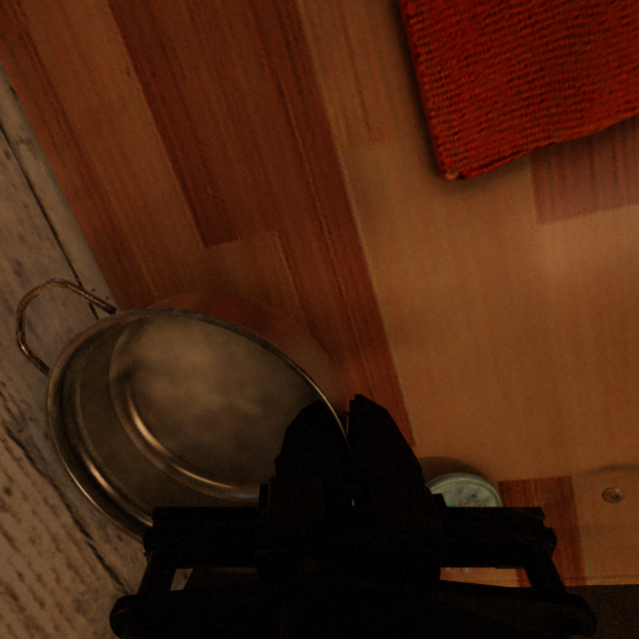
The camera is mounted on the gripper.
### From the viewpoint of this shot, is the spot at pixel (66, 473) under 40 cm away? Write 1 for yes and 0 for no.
1

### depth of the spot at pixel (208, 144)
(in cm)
17.0 cm.

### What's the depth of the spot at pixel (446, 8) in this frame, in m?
0.134 m.

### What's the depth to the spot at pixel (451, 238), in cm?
16.8 cm.

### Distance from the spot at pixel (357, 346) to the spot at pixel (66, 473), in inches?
4.3 in.

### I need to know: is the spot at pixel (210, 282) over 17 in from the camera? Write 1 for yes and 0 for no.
0

